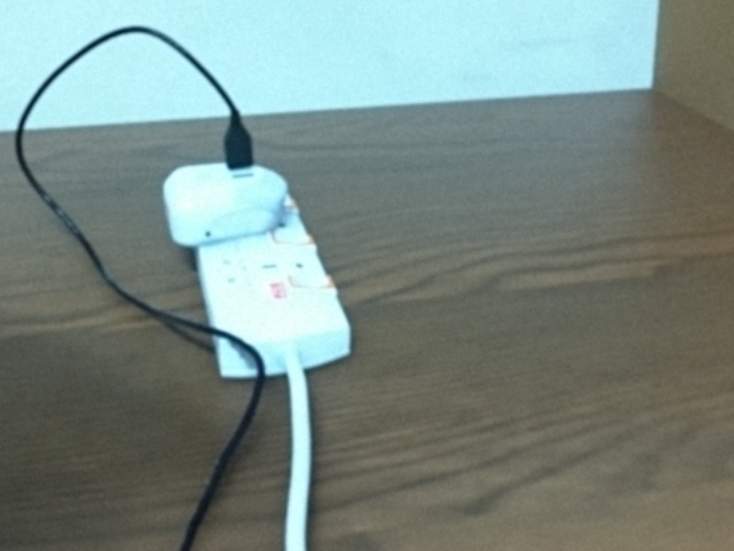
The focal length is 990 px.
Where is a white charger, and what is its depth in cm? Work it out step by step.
Position in the image: (215, 197)
Edges: (165, 209), (285, 197)
Size in the image = sqrt((285 - 165)^2 + (209 - 197)^2) = 121 px
Physical size: about 6.8 cm
Distance = focal length * physical size / size in the image = 990 * 6.8 / 121 = 55.6 cm
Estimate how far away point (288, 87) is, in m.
0.845
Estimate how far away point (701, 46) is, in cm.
82.3
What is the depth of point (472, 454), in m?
0.432
